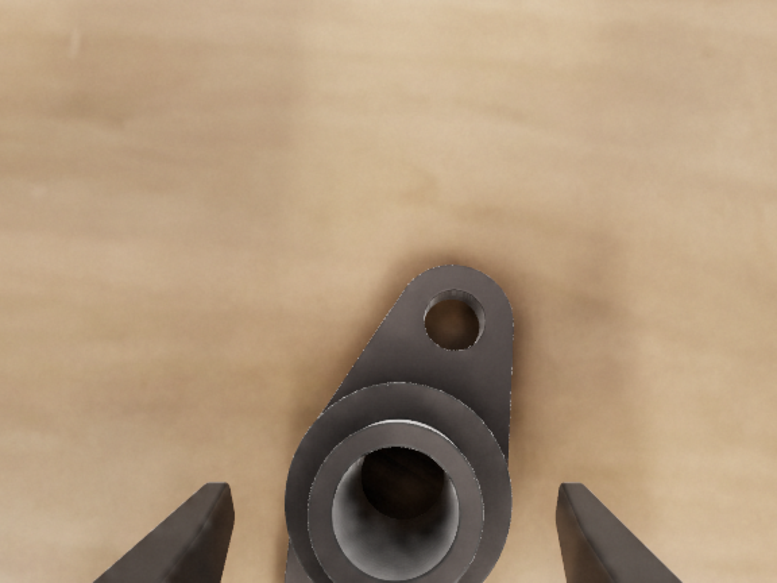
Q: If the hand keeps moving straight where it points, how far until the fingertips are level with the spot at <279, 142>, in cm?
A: 8.0cm
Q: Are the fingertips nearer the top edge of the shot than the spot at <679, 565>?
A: yep
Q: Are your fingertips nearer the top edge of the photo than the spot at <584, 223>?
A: nope
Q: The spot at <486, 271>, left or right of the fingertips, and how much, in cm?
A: 2.3cm right
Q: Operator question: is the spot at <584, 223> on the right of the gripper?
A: yep
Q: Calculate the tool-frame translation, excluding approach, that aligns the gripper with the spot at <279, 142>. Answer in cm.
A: 3.5cm left, 5.6cm up
